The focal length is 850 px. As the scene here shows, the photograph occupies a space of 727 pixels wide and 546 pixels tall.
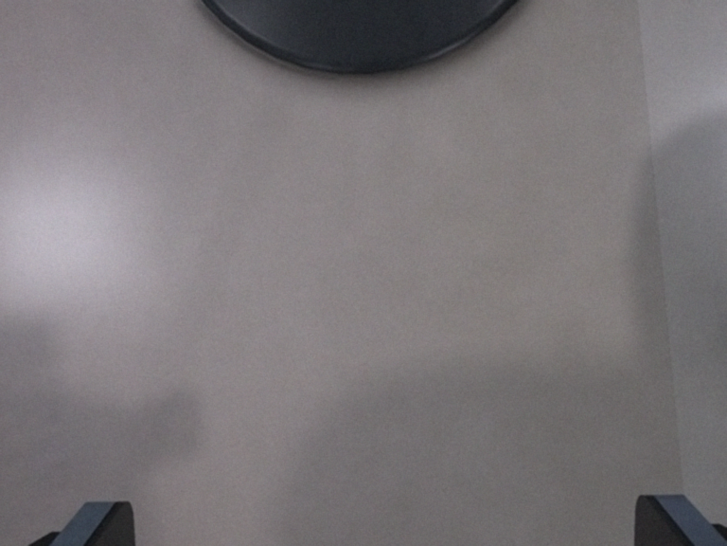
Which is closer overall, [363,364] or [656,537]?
[656,537]

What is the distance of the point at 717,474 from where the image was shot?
18.58 inches

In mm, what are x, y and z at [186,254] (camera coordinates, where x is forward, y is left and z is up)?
(495, 103, 11)

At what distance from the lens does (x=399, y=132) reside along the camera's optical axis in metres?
0.479

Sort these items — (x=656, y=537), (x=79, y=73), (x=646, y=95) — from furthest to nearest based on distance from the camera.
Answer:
(x=79, y=73), (x=646, y=95), (x=656, y=537)

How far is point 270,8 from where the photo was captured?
1.523 ft

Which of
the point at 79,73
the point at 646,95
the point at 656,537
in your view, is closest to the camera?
the point at 656,537

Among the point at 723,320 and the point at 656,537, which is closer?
the point at 656,537

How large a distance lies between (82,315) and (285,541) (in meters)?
0.179

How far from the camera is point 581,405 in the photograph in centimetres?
47.7

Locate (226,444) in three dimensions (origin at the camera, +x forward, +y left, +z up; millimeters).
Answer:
(499, 80, -100)

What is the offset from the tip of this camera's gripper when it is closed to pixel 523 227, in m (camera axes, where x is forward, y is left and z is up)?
(0.324, -0.086, 0.072)

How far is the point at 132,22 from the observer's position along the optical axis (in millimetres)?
490

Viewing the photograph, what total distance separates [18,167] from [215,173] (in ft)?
0.391

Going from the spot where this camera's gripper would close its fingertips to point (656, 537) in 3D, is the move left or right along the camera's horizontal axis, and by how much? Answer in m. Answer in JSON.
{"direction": "right", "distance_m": 0.042}

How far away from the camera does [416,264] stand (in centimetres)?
48.2

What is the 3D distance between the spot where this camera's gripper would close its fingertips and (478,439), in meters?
0.342

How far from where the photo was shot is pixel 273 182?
0.487 m

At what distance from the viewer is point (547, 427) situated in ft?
1.574

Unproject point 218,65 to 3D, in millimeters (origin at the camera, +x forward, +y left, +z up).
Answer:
(487, 83, 119)

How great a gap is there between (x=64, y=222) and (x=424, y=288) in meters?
0.215

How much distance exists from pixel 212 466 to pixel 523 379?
0.188 meters

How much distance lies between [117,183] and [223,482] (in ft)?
0.611

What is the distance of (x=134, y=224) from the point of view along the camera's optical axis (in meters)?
0.497

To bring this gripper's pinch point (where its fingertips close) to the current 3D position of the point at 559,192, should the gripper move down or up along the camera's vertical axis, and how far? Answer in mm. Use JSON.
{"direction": "up", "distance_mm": 91}

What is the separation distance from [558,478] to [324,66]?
0.265 m
